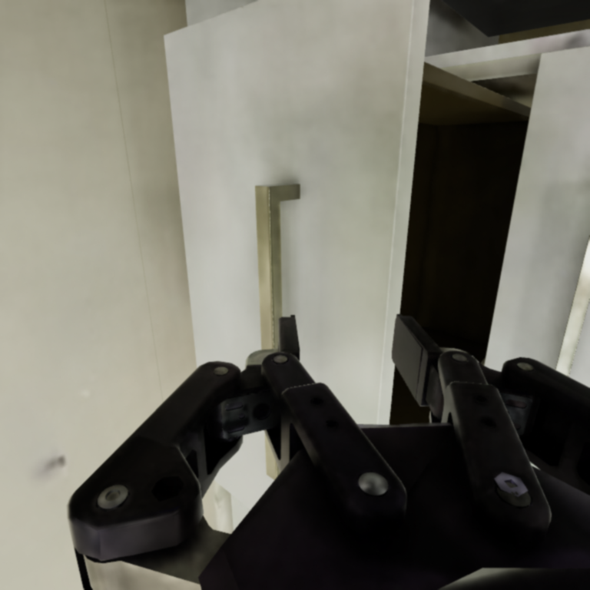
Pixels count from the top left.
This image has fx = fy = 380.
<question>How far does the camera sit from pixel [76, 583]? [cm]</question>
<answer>84.3 cm</answer>
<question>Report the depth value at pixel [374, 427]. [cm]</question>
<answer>9.6 cm</answer>
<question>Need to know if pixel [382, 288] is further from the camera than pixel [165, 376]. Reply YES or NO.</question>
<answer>NO</answer>
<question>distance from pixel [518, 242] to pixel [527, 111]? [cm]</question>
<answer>20.9 cm</answer>
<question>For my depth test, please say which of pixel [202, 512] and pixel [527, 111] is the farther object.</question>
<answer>pixel [527, 111]</answer>
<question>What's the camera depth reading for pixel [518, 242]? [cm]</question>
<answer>42.3 cm</answer>
